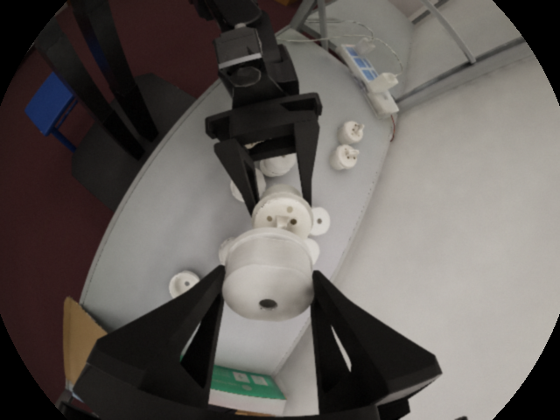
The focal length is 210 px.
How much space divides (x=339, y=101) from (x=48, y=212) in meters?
1.553

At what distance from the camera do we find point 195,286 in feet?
0.241

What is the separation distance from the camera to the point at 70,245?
0.712 metres

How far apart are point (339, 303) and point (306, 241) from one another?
236mm

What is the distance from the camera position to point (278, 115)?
0.504ft

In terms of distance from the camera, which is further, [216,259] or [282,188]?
[216,259]

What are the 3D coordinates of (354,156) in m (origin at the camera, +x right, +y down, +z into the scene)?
(0.143, -0.103, 0.367)

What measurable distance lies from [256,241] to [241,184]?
0.242ft

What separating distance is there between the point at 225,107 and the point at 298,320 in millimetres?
426

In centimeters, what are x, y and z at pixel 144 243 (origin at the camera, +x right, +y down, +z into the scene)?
(-21.7, 5.4, 27.8)

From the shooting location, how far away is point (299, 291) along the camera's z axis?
0.089 metres

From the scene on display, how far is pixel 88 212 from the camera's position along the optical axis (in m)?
0.774

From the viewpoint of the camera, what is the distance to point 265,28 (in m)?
0.164

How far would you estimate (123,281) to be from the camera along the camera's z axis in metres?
0.258

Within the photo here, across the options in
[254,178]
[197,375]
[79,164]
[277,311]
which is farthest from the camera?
[79,164]

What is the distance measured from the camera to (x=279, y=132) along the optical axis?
6.32 inches

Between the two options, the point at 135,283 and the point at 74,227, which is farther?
the point at 74,227
